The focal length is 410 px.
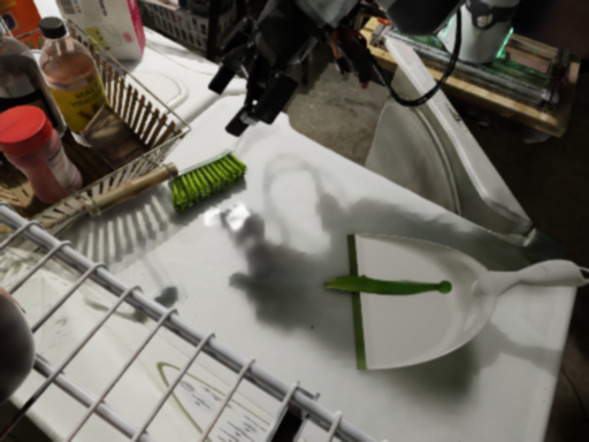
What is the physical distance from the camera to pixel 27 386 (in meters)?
0.395

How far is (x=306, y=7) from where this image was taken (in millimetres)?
434

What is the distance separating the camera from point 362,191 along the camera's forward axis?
68.0 cm

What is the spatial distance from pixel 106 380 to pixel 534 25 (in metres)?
1.371

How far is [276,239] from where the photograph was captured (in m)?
0.608

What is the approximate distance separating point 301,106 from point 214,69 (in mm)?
1300

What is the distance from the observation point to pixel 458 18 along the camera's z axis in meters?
0.556

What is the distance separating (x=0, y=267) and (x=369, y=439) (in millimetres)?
461

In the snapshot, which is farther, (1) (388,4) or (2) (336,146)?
(2) (336,146)

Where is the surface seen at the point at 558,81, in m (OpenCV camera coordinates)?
(0.699, -0.370, 1.074)

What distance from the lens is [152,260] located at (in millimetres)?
567

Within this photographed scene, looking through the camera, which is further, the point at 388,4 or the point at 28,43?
the point at 28,43

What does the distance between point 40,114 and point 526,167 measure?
7.010 ft

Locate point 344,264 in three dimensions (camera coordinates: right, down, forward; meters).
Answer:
(0.074, 0.063, 0.597)

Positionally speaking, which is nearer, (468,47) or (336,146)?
(468,47)

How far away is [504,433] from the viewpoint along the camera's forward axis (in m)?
0.486

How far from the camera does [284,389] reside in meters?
0.202
